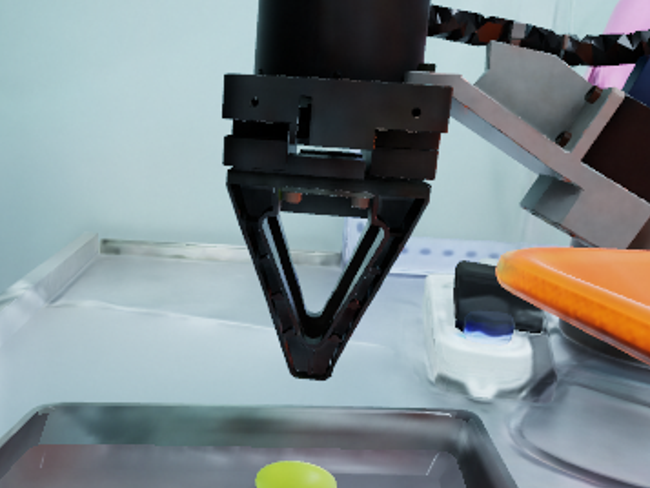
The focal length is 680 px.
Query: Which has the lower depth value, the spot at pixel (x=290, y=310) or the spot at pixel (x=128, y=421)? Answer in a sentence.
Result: In the comparison between the spot at pixel (x=290, y=310) and the spot at pixel (x=128, y=421), the closer to the camera is the spot at pixel (x=290, y=310).
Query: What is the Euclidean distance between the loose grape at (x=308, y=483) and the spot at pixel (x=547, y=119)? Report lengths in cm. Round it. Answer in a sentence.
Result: The distance of the loose grape at (x=308, y=483) from the spot at pixel (x=547, y=119) is about 15 centimeters.
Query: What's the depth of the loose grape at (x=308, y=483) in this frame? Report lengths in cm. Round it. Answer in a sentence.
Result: The loose grape at (x=308, y=483) appears at a camera distance of 26 centimeters.
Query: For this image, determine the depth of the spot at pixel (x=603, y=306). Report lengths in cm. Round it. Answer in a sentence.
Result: The spot at pixel (x=603, y=306) has a depth from the camera of 11 centimeters.
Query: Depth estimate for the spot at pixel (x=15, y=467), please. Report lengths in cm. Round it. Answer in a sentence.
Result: Along the camera's viewing axis, the spot at pixel (x=15, y=467) is 25 centimeters out.
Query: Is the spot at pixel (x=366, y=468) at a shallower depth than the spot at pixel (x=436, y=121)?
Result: No.
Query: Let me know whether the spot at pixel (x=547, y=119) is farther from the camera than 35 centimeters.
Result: No.
